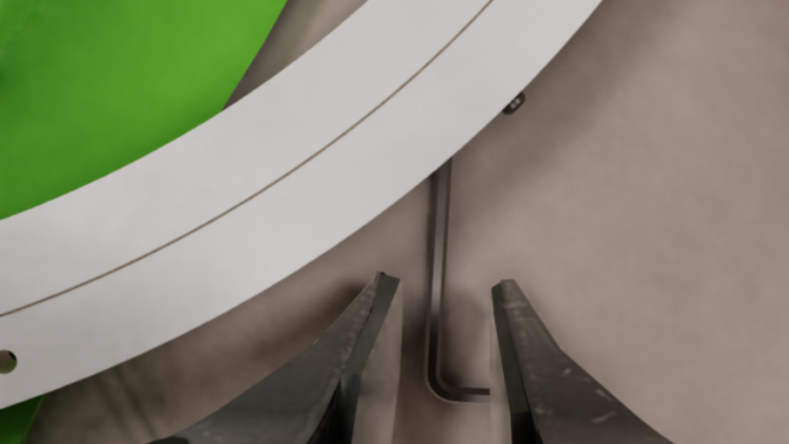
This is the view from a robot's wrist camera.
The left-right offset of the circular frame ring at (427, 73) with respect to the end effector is 3 millimetres to the left.
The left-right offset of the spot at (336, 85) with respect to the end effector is 17 millimetres to the left.
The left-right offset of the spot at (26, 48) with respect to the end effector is 86 millimetres to the left.
